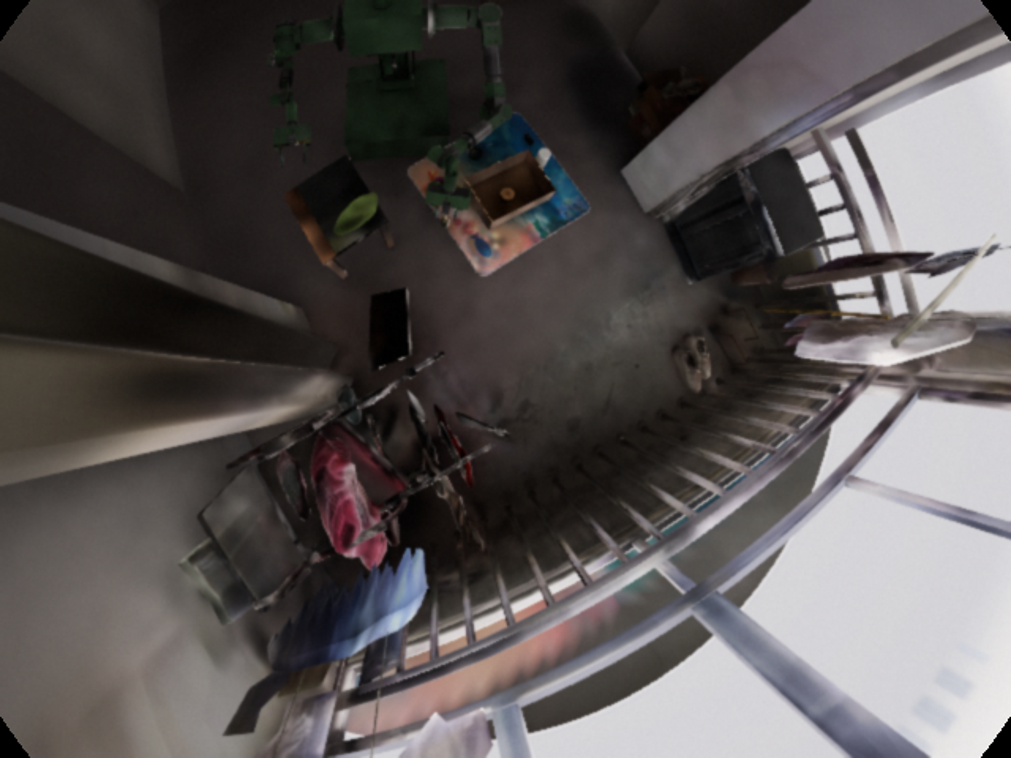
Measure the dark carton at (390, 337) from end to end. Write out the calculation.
True size ~ 34.4 cm
Opposite edges: (390, 290), (390, 364)
Size in pixels = 364 - 290 = 74 px
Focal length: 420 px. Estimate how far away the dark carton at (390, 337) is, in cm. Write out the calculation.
Depth = focal length * true size / size in pixels = 420 * 34.4 / 74 = 195.2 cm
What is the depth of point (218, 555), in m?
1.056
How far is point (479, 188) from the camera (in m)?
1.595
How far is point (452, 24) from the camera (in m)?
1.100
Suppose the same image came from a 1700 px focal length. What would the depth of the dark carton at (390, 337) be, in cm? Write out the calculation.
Depth = focal length * true size / size in pixels = 1700 * 34.4 / 74 = 790.3 cm
